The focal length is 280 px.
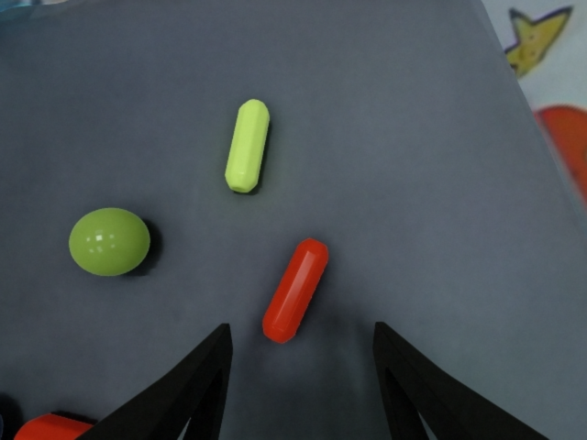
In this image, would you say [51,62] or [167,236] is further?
[51,62]

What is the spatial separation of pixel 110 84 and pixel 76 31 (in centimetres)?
5.1

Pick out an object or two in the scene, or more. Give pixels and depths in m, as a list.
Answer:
- green ball [125, 249]: 0.137 m
- red stick [299, 272]: 0.143 m

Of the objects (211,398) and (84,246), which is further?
(84,246)

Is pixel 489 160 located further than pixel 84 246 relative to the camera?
Yes

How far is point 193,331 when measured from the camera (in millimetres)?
155

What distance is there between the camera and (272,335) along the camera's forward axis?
13.9 cm

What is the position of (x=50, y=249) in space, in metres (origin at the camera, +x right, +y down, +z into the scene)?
(-0.142, 0.017, 0.165)

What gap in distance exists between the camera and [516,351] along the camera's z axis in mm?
151

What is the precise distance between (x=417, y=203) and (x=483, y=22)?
139 mm

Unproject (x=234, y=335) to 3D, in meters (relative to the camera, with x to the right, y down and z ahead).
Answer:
(-0.032, 0.063, 0.154)

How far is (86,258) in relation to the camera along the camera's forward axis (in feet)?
0.433

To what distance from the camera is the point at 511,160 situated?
0.173 m

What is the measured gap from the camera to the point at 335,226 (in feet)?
0.544

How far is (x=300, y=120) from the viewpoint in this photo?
0.180 metres

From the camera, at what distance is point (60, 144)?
0.179 m

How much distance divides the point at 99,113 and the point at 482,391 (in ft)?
0.908

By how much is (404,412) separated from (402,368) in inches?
0.74
